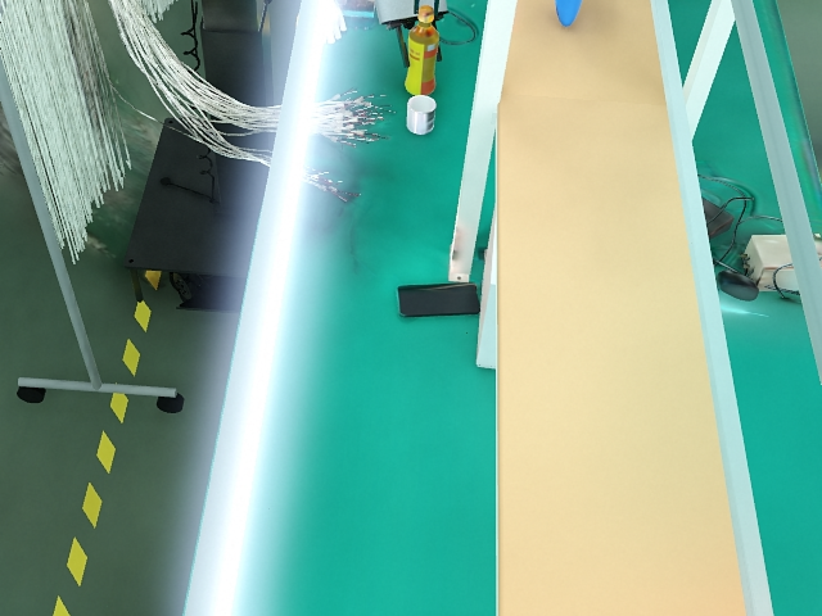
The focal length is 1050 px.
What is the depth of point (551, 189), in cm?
164.4
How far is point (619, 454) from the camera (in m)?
1.350
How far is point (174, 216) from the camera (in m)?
2.799
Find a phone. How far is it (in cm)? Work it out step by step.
Location: (461, 298)
Edge pixels: (396, 301), (478, 298)
Span in pixels = √((478 - 396)² + (301 - 298)²) = 82 px
Real span ≈ 16.1 cm
Distance from the camera = focal length · real span / span in pixels = 1050 · 16.1 / 82 = 206.2 cm
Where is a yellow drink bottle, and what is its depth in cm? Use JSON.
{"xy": [419, 45], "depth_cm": 232.9}
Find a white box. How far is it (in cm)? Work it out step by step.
Location: (764, 258)
Edge pixels: (766, 235), (766, 291)
Span in pixels = 291 - 235 = 56 px
Real span ≈ 11.4 cm
Distance from the camera = focal length · real span / span in pixels = 1050 · 11.4 / 56 = 213.8 cm
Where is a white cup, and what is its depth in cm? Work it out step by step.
Location: (421, 113)
Edge pixels: (421, 94), (421, 134)
Span in pixels = 134 - 94 = 40 px
Real span ≈ 8.9 cm
Distance from the camera = focal length · real span / span in pixels = 1050 · 8.9 / 40 = 233.6 cm
